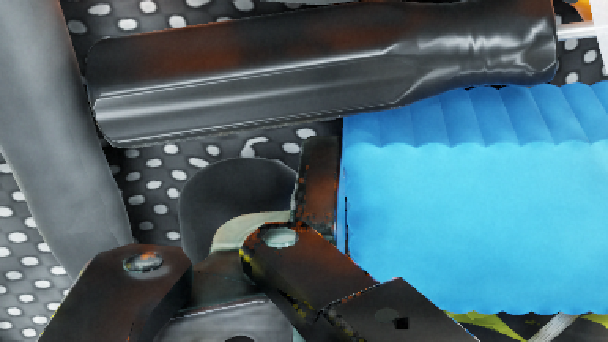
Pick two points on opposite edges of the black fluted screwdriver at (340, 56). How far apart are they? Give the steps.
Physical size ≈ 2.2 cm
Opposite edges: (333, 5), (349, 116)
Size in pixels = √((349 − 333)² + (116 − 5)²) = 112 px
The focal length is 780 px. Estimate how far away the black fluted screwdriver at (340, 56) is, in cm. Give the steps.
Depth = focal length × physical size / size in pixels = 780 × 2.2 / 112 = 15.3 cm
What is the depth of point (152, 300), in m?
0.096
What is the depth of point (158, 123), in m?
0.153
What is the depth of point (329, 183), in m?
0.129
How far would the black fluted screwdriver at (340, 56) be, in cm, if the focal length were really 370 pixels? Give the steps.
Depth = focal length × physical size / size in pixels = 370 × 2.2 / 112 = 7.3 cm
